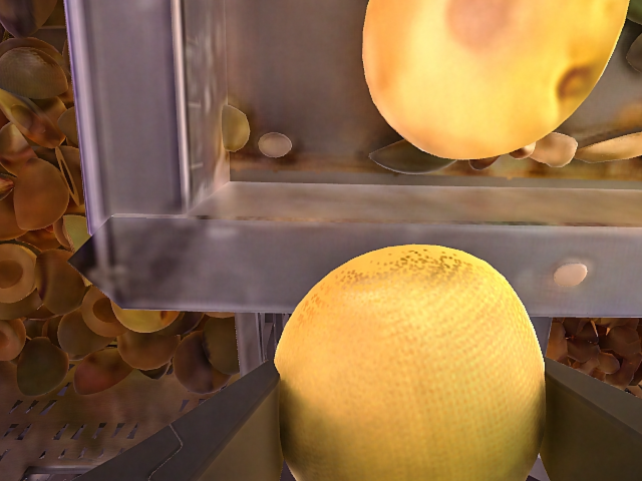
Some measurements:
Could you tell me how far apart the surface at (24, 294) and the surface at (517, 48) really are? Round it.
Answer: The surface at (24, 294) and the surface at (517, 48) are 48 cm apart.
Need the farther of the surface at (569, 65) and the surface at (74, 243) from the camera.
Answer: In this photo, of the surface at (569, 65) and the surface at (74, 243), the more distant one is the surface at (74, 243).
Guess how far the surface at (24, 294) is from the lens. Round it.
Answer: Measured from the camera, the surface at (24, 294) is 48 cm away.
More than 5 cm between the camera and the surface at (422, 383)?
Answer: yes
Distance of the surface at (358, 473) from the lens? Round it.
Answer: The camera sees the surface at (358, 473) at a depth of 8 cm.
